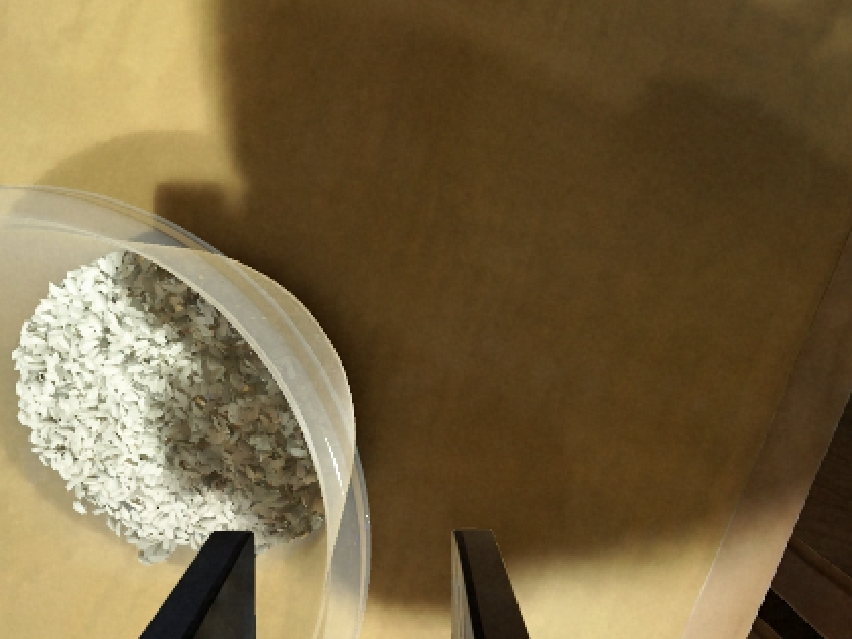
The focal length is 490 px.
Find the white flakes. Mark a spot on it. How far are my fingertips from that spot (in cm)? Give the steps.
Where the fingertips would meet: at (355, 584), depth ~ 8.5 cm
White flakes: at (49, 367), depth ~ 15.7 cm
Forward = object depth - fingertip depth = 15.7 - 8.5 = 7.2 cm
Right of the fingertips ~ -10.5 cm
Down from the fingertips ~ -2.4 cm
Distance = sqrt(forward**2 + right**2 + down**2) = sqrt(7.2**2 + (-10.5)**2 + (-2.4)**2) = 13.0 cm
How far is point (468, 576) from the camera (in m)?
0.070
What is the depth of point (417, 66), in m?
0.159
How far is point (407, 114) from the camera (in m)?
0.160
